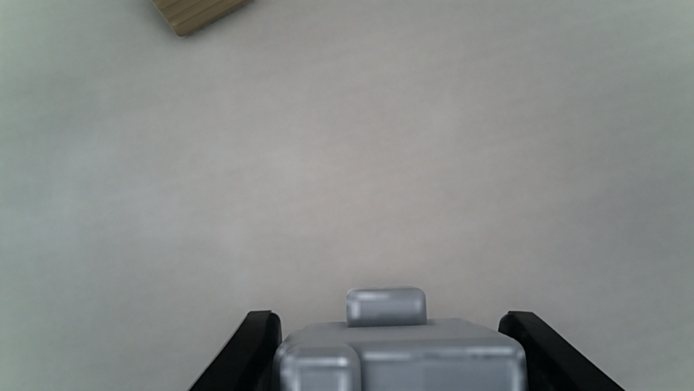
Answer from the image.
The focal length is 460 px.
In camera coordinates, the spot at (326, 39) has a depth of 0.17 metres.
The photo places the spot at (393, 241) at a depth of 0.16 metres.
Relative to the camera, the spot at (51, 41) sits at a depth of 0.17 metres.
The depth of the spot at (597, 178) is 0.16 metres.
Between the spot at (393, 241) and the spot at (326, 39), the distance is 0.08 metres.
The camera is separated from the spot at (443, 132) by 0.16 metres.
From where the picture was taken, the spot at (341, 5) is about 0.17 metres away.
